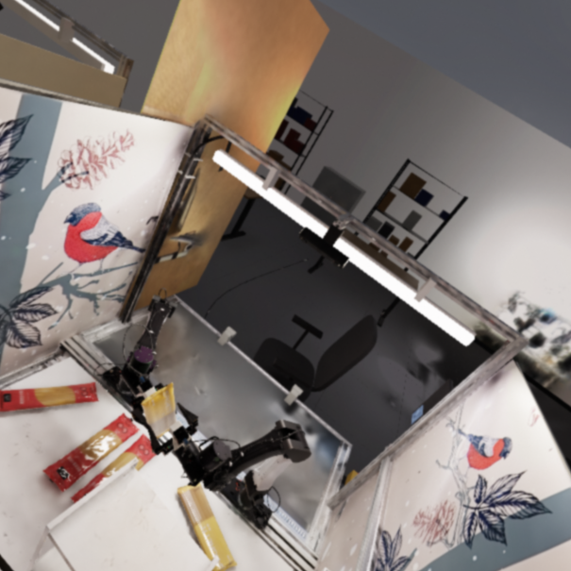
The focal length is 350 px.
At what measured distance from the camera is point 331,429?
1.801m

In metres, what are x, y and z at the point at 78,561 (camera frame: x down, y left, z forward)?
(0.518, 0.390, 0.664)

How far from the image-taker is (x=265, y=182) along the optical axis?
113.9cm

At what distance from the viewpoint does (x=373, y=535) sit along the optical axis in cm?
98.7

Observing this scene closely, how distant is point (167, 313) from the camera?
4.176 ft

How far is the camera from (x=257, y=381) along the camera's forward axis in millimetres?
1781

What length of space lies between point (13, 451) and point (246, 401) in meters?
0.874

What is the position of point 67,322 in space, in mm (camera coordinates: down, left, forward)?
(138, 833, 1326)

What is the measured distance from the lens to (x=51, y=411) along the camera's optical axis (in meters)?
1.163

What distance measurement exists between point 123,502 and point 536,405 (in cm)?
95.9

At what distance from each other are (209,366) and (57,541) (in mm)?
1030

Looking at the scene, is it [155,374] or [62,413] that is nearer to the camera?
[62,413]

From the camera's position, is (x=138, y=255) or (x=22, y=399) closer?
(x=22, y=399)

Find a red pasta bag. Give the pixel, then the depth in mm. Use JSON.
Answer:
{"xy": [103, 444], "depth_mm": 1143}

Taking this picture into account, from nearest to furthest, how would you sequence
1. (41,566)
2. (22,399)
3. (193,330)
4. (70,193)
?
1. (41,566)
2. (70,193)
3. (22,399)
4. (193,330)

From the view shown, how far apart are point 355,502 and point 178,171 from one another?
137.8 centimetres

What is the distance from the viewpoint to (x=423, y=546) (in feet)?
2.676

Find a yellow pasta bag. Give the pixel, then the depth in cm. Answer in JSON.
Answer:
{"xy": [196, 494], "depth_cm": 117.7}

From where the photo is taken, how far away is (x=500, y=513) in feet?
2.247
